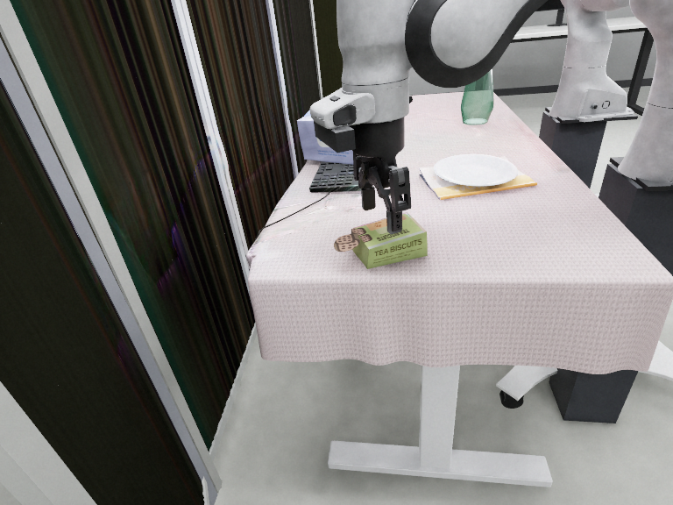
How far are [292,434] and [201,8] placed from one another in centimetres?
124.7

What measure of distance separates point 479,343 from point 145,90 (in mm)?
825

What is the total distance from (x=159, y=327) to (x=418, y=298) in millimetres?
567

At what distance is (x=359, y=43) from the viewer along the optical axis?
0.469 metres

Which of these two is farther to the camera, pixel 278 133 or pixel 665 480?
pixel 278 133

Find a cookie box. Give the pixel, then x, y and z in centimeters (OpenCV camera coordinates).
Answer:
(373,238), at (5.9, -2.1, 63.1)

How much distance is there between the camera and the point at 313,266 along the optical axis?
0.661 m

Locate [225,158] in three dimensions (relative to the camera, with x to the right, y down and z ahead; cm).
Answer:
(-34.0, -28.9, 122.9)

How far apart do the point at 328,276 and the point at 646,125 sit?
702mm

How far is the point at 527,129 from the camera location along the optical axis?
3.862 ft

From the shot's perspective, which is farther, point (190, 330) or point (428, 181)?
point (190, 330)

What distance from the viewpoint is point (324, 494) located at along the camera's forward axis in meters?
1.066

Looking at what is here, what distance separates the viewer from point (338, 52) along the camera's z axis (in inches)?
82.39

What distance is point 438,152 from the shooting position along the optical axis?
1075mm

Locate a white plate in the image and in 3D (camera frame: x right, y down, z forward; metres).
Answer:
(466, 169), at (0.298, -0.189, 0.917)

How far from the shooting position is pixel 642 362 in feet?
2.037

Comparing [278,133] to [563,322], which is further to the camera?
[278,133]

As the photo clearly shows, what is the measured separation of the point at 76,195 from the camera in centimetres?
63.1

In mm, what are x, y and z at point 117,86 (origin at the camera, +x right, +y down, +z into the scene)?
(-411, -312, 754)

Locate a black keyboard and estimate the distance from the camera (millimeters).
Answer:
(326, 174), 975 millimeters
